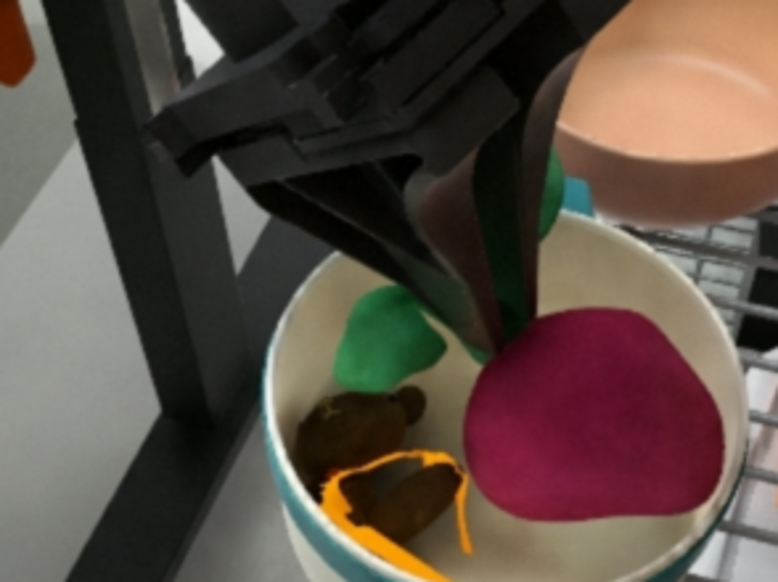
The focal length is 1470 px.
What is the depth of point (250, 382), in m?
1.248
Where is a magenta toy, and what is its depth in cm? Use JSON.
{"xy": [583, 411], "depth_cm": 35.6}
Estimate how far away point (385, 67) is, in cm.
25.9
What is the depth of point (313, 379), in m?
0.427
